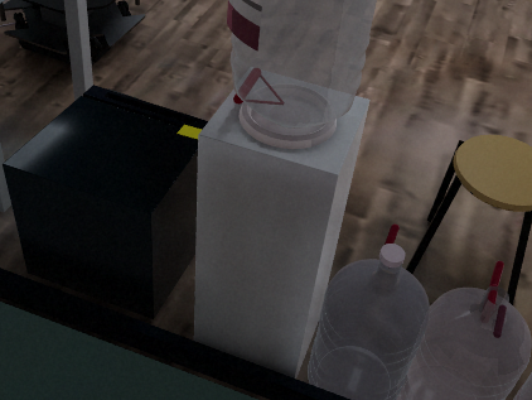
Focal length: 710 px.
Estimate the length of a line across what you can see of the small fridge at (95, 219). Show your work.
Real span ~ 59.0 cm
Opposite edges: (72, 290), (136, 97)
Span in the image = sqrt((136 - 72)**2 + (290 - 97)**2) = 203 px
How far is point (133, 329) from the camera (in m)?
1.963
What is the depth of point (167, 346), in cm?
195.6
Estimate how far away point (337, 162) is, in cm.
143.8
